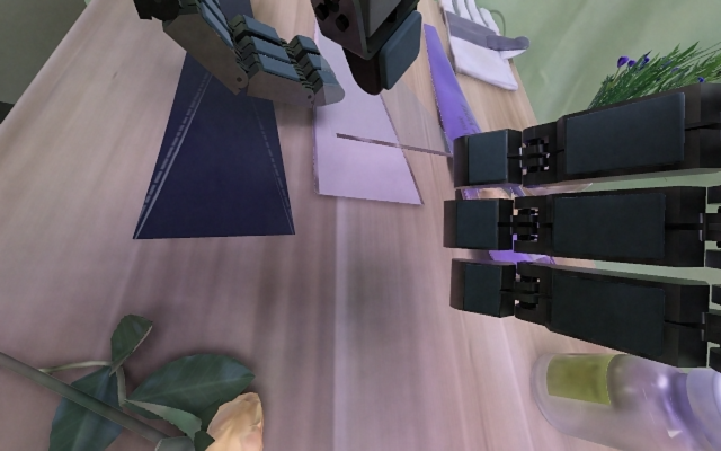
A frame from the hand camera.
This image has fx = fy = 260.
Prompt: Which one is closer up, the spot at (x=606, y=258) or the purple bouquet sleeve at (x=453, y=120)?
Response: The spot at (x=606, y=258) is nearer the lens.

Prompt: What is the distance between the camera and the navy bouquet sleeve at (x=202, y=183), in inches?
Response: The depth is 8.4 inches.

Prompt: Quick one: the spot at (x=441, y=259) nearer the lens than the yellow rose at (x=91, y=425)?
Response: no

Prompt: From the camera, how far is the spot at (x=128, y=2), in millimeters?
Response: Somewhere near 264 millimeters.

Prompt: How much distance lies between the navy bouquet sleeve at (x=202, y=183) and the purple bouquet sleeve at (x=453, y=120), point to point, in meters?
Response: About 0.304 meters apart.

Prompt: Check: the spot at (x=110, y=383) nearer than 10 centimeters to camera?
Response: no

